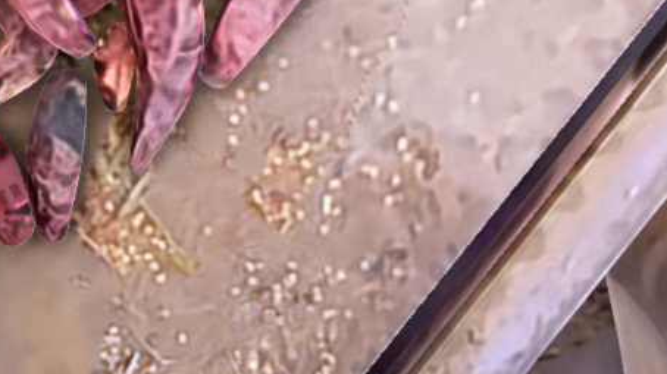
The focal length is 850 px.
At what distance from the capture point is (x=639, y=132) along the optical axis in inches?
14.21

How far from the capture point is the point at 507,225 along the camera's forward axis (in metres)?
0.394

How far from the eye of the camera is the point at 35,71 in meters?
0.329

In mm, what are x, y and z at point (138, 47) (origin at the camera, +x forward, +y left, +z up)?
(321, 74, 53)

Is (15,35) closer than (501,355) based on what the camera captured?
Yes

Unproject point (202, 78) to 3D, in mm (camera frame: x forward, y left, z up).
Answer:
(334, 52, 43)

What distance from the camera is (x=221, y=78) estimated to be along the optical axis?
33.3 cm

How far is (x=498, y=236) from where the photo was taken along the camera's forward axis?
39.4cm

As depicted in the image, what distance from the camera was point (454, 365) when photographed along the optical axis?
1.191 feet

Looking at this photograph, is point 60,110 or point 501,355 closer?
point 60,110

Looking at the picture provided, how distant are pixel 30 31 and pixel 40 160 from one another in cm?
5.0

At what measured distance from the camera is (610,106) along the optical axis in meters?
0.381

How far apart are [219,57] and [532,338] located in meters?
0.176

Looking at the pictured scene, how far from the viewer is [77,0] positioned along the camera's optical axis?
0.326m

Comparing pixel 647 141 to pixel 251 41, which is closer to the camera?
pixel 251 41

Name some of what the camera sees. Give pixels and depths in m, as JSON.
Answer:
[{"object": "elongated vegetable", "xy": [62, 145], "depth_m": 0.329}, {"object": "bent chili", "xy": [46, 5], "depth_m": 0.309}]

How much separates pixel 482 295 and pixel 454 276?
0.223 meters

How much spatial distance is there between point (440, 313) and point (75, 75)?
191 mm
